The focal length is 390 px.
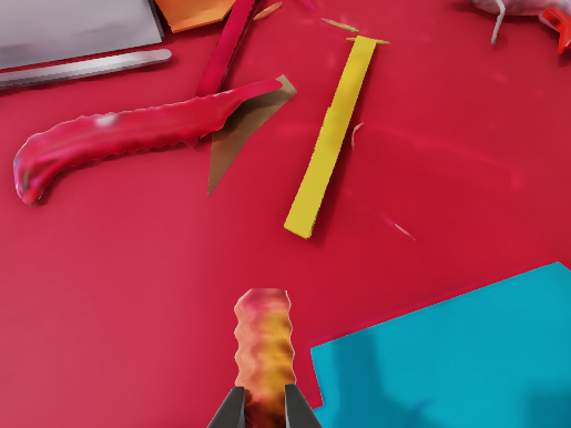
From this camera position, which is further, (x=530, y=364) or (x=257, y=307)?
(x=530, y=364)

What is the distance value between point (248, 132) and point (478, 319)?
0.489ft

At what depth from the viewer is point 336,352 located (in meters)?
0.167

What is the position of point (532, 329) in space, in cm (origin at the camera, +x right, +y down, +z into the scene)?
(11.2, 5.3, 17.5)

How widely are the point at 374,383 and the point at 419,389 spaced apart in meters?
0.019

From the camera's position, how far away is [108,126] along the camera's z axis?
202 millimetres

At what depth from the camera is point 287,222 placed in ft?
0.594

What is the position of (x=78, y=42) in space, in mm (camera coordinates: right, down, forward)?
(-120, -99, 231)

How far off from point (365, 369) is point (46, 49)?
0.798ft

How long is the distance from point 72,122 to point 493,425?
241 mm

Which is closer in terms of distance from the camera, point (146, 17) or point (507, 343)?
point (507, 343)

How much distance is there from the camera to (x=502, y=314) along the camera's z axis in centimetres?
17.8

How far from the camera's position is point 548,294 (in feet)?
0.600

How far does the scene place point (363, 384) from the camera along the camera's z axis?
162 millimetres

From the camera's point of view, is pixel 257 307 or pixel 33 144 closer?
pixel 257 307

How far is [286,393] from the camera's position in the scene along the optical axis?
94 millimetres

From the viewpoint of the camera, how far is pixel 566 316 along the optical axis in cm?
17.9
